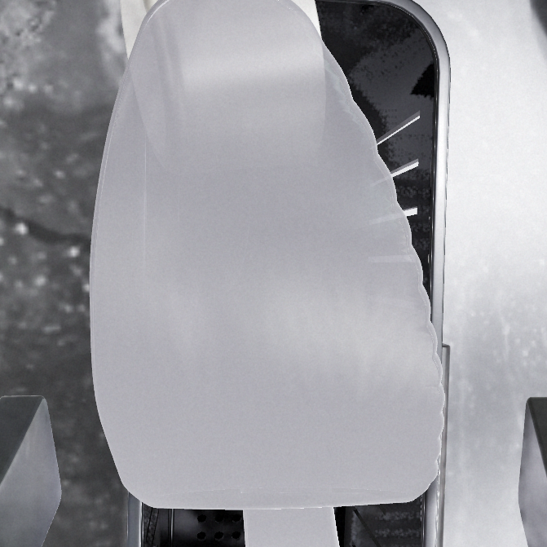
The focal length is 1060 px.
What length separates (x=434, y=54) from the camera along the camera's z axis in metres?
0.21

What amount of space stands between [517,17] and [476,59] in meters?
0.02

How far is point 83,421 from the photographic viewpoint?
31.1 centimetres

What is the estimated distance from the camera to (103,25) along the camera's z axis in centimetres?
31.1

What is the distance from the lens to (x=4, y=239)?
1.011 feet

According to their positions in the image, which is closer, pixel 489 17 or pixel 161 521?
pixel 161 521

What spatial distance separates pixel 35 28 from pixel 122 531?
14.6 cm

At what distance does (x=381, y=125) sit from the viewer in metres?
0.27

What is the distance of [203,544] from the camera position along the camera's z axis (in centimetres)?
30.4

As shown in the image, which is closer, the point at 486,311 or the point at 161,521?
the point at 161,521

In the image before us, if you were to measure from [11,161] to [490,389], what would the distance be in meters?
0.16

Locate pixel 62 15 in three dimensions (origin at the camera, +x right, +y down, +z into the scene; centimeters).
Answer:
(-5.9, -7.2, 30.9)

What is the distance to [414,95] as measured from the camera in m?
0.23

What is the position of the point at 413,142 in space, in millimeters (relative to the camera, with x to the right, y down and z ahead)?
(30, -28, 226)

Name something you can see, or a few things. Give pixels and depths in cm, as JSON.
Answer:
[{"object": "grey serving utensil", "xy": [253, 388], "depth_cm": 16.7}]

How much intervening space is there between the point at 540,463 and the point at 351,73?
5.52 inches

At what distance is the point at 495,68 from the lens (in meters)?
0.32
